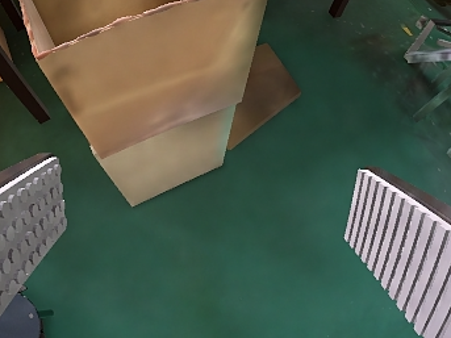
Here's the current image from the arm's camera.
Input: Please report the distance between the fingertips and the spot at pixel [147, 32].
Output: Estimated at 341 mm.
Input: Please report the distance between the fingertips and the spot at pixel [113, 41].
Output: Estimated at 333 mm.
Input: Please report the distance between the fingertips and the spot at pixel [193, 3].
Output: Estimated at 342 mm.
